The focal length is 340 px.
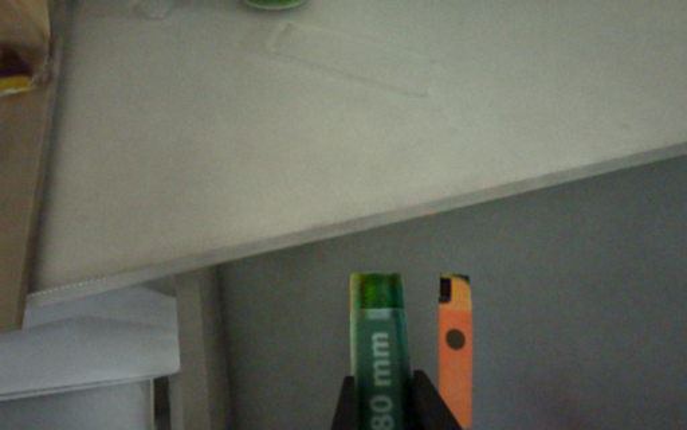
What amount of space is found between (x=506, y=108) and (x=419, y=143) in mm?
47

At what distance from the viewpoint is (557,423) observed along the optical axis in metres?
0.17

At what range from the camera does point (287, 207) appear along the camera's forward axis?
14.4 cm

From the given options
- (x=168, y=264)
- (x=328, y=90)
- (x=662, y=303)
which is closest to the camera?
(x=168, y=264)

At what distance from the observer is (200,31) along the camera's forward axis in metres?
0.18

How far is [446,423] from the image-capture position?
0.294 ft

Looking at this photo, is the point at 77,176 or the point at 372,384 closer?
the point at 372,384

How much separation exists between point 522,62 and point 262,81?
0.432ft

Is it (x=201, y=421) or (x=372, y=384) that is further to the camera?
(x=201, y=421)

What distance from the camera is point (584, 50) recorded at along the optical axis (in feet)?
0.57

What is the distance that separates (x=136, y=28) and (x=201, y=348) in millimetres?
172

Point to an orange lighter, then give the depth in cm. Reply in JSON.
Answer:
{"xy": [451, 309], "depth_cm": 19.0}

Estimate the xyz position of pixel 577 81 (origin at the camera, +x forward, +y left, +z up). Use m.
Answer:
(0.167, -0.115, 0.066)

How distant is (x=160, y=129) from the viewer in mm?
159

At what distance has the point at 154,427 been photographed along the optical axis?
86.3 centimetres

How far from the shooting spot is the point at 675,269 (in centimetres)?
19.7

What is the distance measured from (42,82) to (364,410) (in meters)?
0.20

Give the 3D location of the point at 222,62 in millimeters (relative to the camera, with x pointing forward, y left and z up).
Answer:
(174, 62, 78)
